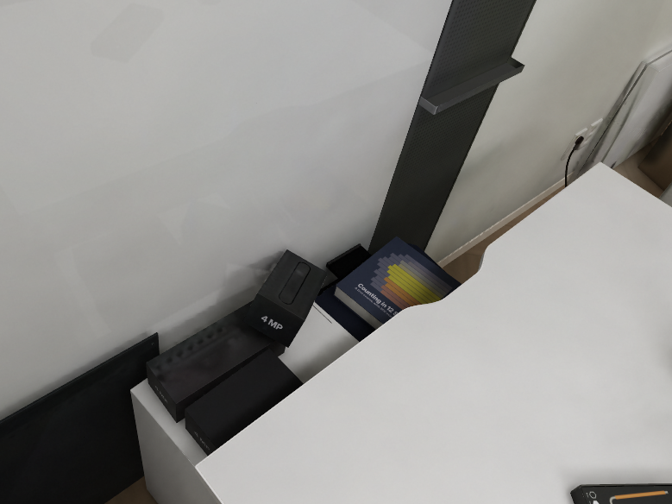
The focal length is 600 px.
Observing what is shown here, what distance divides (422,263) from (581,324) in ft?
1.338

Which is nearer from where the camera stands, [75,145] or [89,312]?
[75,145]

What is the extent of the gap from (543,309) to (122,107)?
84.6 cm

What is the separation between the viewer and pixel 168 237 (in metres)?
0.964

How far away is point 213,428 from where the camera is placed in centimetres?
101.4

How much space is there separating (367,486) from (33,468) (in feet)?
2.156

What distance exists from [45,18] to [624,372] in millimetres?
1064

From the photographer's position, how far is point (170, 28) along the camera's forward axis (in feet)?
2.293

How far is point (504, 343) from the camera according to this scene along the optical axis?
110.5 cm

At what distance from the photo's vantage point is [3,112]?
61.5 centimetres

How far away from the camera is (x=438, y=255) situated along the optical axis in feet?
6.852

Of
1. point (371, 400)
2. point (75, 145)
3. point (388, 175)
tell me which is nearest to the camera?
point (75, 145)

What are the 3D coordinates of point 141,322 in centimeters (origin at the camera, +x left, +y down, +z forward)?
(35.9, 12.9, 107.2)

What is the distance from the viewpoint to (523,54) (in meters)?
1.472

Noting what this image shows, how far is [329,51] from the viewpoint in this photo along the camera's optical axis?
0.939 meters

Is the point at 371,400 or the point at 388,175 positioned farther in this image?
the point at 388,175

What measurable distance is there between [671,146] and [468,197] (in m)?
1.276

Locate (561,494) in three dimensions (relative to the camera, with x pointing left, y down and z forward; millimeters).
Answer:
(-336, 365, 942)

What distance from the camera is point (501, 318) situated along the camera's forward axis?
1140mm

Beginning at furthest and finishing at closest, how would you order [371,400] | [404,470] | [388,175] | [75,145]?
[388,175], [371,400], [404,470], [75,145]

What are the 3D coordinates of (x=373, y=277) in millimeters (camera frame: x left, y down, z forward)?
(-85, 59, 1415)

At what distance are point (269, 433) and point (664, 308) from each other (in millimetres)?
826
